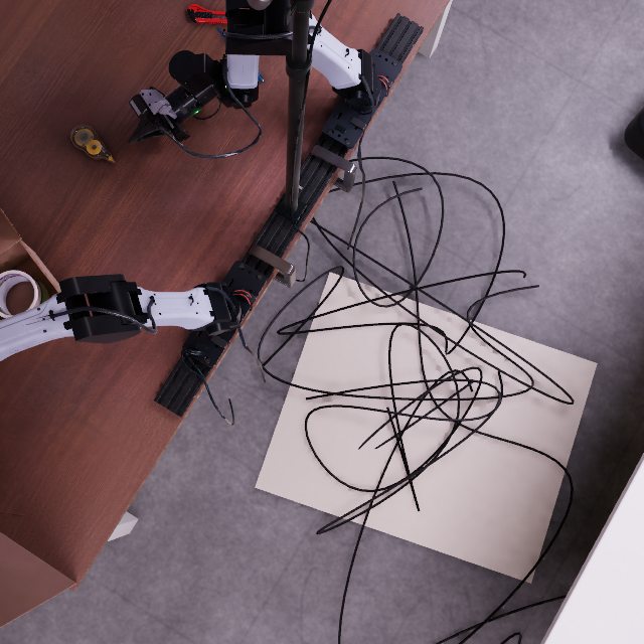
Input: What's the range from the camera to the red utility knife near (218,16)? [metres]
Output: About 2.0 meters from the camera.
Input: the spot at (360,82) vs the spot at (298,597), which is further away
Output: I think the spot at (298,597).
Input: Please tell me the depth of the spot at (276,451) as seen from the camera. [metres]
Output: About 2.6 meters.
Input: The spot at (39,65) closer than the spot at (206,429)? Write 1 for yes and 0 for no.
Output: 1
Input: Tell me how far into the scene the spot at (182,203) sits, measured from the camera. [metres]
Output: About 1.9 meters from the camera.
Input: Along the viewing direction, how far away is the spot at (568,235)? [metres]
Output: I'd estimate 2.7 meters.
